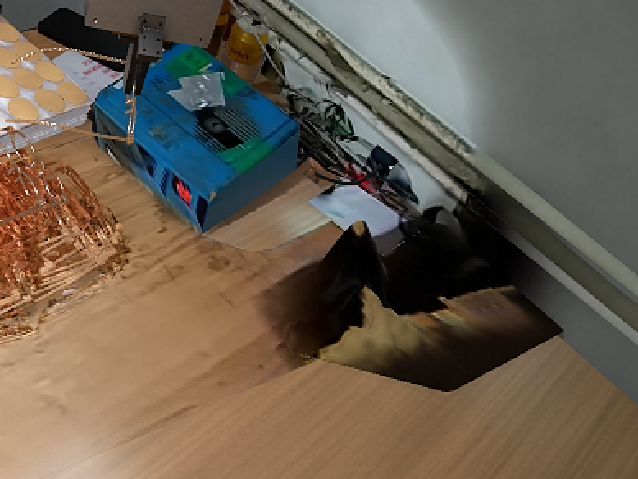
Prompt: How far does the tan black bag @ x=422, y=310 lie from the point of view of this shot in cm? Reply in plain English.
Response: About 109.5 centimetres from the camera.

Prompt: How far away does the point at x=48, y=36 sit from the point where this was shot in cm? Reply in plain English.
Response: About 122.6 centimetres from the camera.

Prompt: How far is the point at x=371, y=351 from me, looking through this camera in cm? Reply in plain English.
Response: Maybe 100.9 centimetres.

